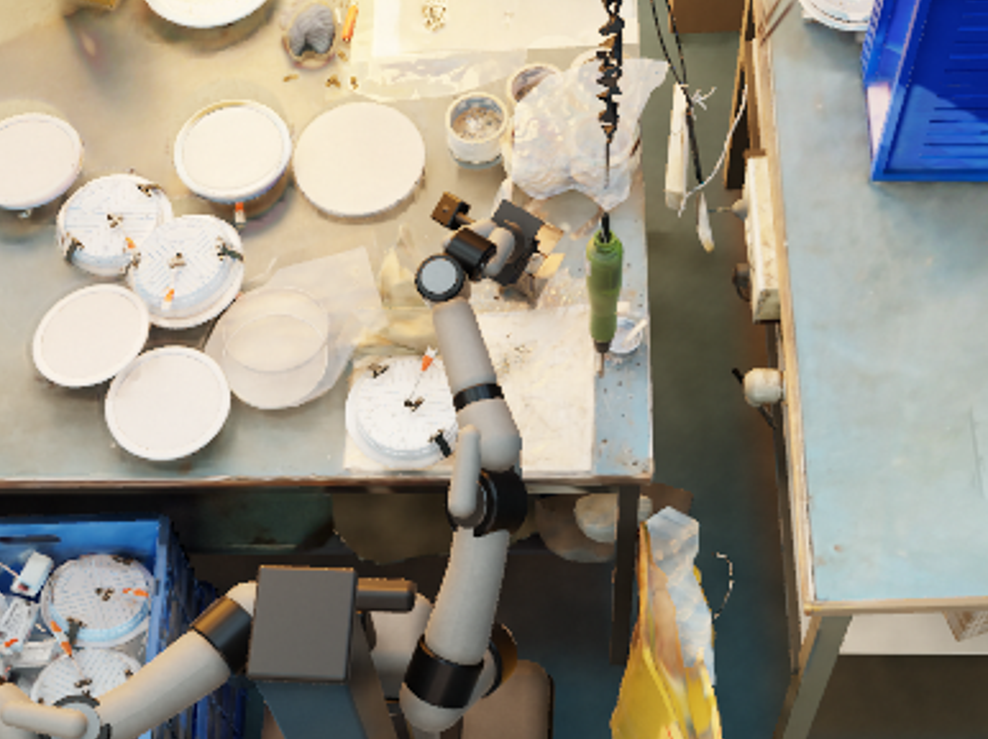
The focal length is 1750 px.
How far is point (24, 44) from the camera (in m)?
2.806
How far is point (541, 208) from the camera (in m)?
2.564
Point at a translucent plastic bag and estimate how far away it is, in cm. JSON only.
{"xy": [262, 341], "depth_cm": 245.7}
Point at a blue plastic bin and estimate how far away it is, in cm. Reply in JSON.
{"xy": [979, 39], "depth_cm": 225.6}
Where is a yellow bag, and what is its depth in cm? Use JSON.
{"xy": [669, 648], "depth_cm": 240.1}
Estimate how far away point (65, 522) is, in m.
2.619
